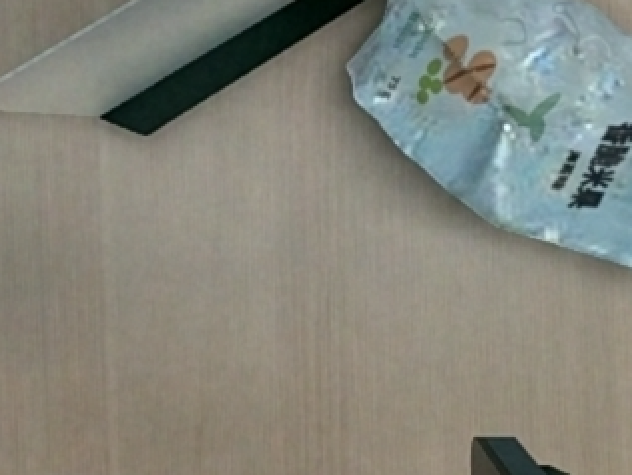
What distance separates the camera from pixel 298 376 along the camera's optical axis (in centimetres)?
50.6

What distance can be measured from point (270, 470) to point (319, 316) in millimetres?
75

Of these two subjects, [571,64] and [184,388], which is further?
[184,388]

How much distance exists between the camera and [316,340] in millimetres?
505

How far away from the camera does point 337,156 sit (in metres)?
0.498

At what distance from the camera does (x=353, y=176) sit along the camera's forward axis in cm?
49.9

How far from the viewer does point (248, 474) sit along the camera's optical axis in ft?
1.669

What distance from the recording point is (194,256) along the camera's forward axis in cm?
50.0

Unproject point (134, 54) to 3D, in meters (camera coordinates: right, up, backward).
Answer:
(-0.066, 0.066, -0.380)

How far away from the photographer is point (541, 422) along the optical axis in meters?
0.510

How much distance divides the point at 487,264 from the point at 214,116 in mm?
145

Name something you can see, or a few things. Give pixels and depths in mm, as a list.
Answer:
- white panel (146, 76): 449 mm

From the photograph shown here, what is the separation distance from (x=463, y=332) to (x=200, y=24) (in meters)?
0.199

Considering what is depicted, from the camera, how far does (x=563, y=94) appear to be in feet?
1.479

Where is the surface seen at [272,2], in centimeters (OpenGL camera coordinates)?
(-1.9, 10.0, -44.9)
